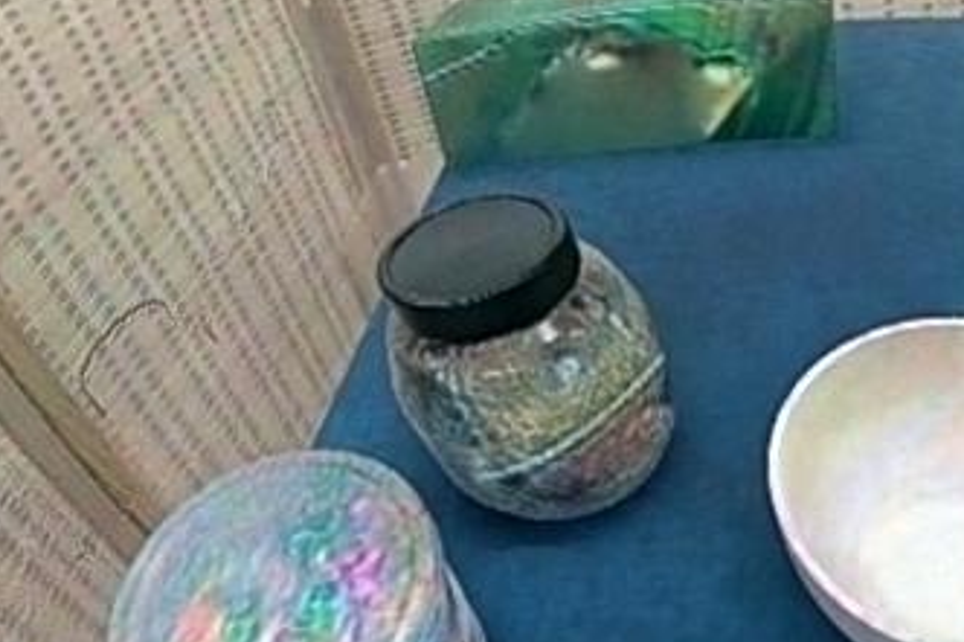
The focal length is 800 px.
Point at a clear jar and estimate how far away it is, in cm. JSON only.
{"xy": [561, 382], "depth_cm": 23.6}
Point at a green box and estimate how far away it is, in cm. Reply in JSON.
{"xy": [608, 100], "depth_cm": 44.6}
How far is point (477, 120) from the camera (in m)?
0.477
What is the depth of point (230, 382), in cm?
61.7
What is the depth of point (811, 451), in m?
0.230
